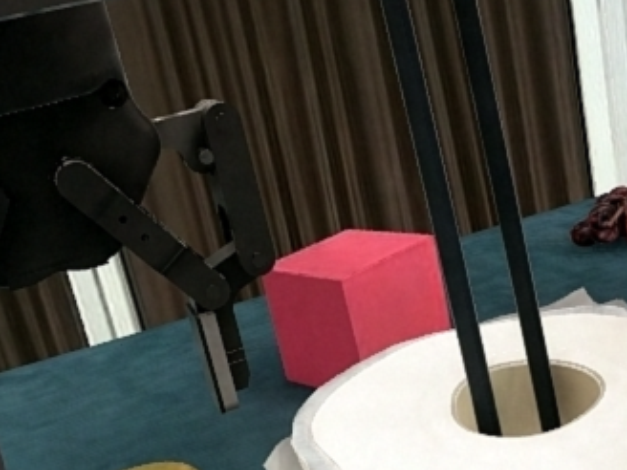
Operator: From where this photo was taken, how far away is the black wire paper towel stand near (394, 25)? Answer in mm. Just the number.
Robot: 209
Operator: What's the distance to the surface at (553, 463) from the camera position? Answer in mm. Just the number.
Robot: 206
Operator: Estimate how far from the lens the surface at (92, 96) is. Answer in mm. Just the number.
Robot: 297
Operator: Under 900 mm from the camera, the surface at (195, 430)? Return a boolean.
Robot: True
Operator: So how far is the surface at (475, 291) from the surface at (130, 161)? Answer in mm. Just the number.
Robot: 370
